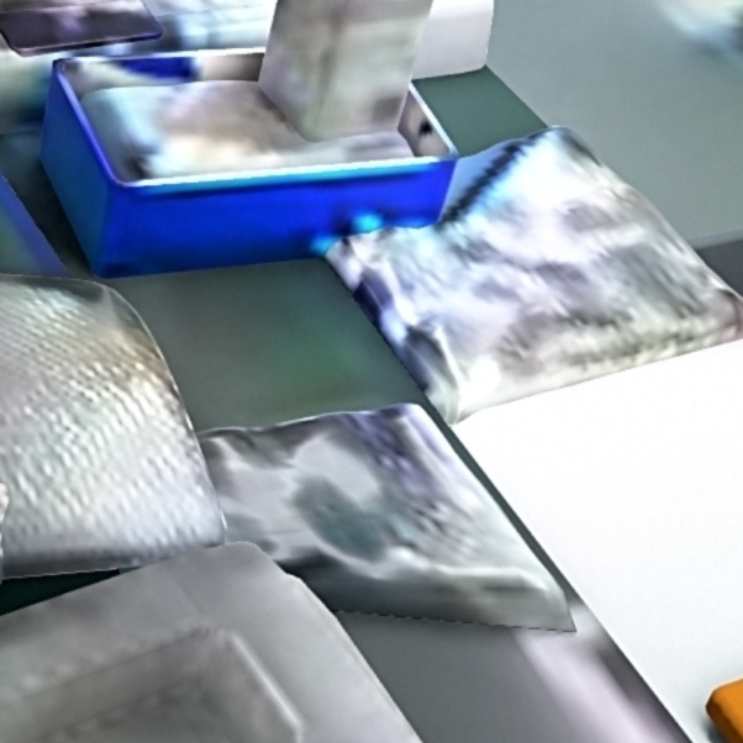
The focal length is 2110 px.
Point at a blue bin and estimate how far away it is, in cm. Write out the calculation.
Pixel: (362, 78)
Edge pixels: (51, 73), (423, 35)
Apparent size = sqrt((423 - 51)^2 + (73 - 35)^2) = 374 px
Actual size: about 14.2 cm
Distance from the camera = focal length * actual size / apparent size = 2110 * 14.2 / 374 = 80.1 cm
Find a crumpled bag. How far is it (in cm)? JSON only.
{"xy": [502, 311], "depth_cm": 80.5}
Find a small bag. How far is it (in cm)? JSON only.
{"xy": [362, 510], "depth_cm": 70.8}
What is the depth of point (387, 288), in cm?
80.3
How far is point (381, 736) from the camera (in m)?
0.57
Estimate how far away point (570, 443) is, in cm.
77.0
